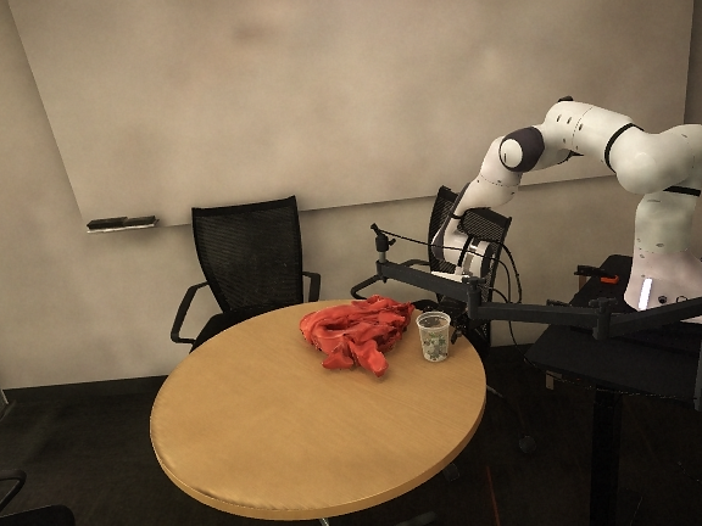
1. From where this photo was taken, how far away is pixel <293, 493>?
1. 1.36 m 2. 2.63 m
1.
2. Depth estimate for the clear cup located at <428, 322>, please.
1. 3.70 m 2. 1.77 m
2.
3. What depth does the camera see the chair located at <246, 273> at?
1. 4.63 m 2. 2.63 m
2.
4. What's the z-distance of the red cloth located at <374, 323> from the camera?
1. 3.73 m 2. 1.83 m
2.
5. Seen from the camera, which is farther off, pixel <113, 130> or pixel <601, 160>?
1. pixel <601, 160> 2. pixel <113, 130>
2.
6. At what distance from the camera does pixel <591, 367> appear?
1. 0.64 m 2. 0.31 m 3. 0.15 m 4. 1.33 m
4.
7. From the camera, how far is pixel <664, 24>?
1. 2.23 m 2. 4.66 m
1.
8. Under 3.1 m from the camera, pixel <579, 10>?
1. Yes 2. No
1.
